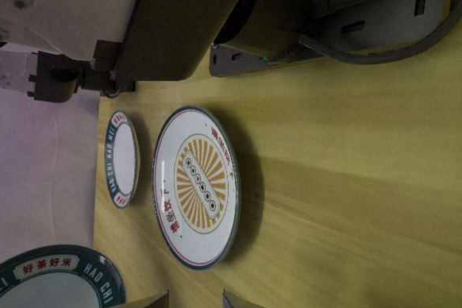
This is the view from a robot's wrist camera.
The lateral offset of the green rimmed white plate at pixel 125,159 from the gripper fingertips is 15.4 centimetres left.
Centering the claw on the white plate at pixel 186,155 means moving it 2.0 centimetres left and 9.5 centimetres up.
Pixel 264,71 is located 19.8 centimetres from the end effector's fingertips.
The gripper is lined up with pixel 335,267 once it moves 10.1 centimetres right and 1.5 centimetres up.
To point right at pixel 294,56, I need to shift 7.3 centimetres right and 17.0 centimetres up.
